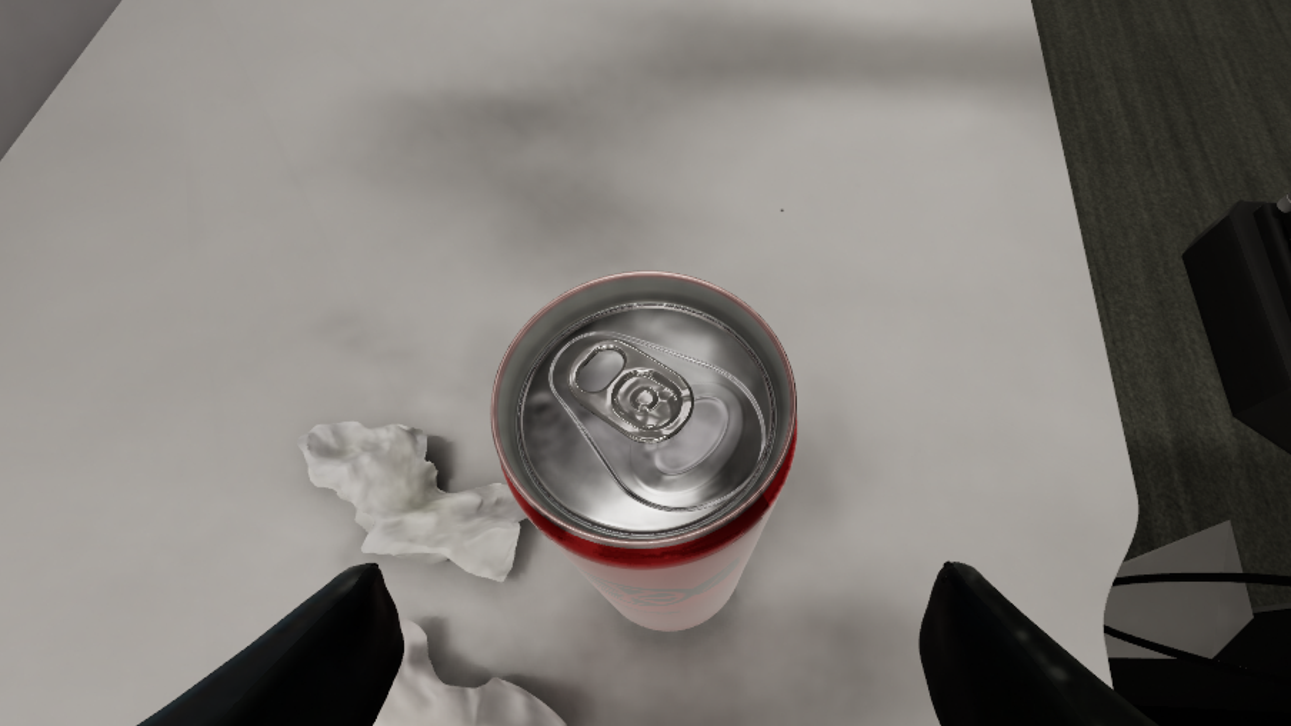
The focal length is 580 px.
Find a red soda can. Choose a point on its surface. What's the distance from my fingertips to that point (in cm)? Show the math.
Where the fingertips would meet: pixel (659, 602), depth ~ 11.0 cm
Red soda can: pixel (666, 445), depth ~ 10.1 cm
Forward = object depth - fingertip depth = 10.1 - 11.0 = -0.9 cm
Right of the fingertips ~ 0.1 cm
Down from the fingertips ~ -2.9 cm
Straight-line distance = sqrt(forward**2 + right**2 + down**2) = sqrt((-0.9)**2 + 0.1**2 + (-2.9)**2) = 3.0 cm
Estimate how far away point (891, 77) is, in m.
0.348
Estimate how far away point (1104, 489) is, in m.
0.247
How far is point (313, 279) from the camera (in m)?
0.292
